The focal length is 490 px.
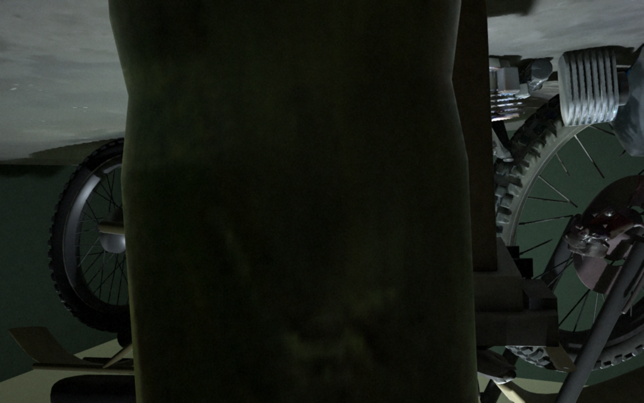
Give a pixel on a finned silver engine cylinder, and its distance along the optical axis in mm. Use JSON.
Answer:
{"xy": [585, 76], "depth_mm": 816}

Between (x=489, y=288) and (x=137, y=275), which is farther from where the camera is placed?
(x=489, y=288)

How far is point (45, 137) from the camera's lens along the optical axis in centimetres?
157.9

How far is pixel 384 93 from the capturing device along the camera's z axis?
6.2 centimetres

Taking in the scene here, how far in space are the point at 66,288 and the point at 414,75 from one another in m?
1.87

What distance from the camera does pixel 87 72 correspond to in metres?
0.80

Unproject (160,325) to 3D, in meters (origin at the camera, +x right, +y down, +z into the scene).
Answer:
(-0.022, 0.017, 0.065)

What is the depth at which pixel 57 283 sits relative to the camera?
1.69 meters

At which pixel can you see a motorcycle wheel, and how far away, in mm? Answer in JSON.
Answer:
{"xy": [521, 174], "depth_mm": 951}

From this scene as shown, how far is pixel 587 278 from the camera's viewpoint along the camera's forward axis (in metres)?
1.07

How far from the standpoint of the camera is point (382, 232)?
0.199ft

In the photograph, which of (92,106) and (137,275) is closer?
(137,275)

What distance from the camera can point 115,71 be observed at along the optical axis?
80.4cm

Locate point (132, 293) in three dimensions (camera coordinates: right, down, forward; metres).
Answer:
(-0.028, 0.014, 0.072)

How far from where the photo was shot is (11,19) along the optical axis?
55.1 cm

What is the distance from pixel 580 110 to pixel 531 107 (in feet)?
2.30

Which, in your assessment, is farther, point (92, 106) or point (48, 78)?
point (92, 106)
